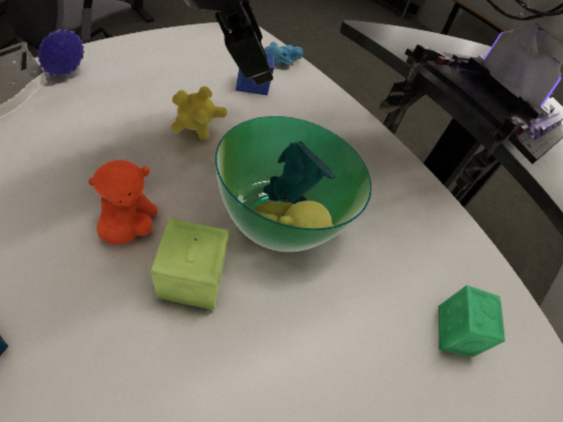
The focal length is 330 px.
<question>Quick check: the light green cube seen at (195, 254) wider than 30 mm? Yes or no?</question>
<answer>Yes</answer>
<question>I want the one farther from the camera, the red toy seen at (113, 185) or the chair.</question>
<answer>The chair</answer>
<question>Depth-wise, which is further back, the grey metal plate seen at (20, 70) or the green cube seen at (480, 328)?</question>
<answer>The grey metal plate</answer>
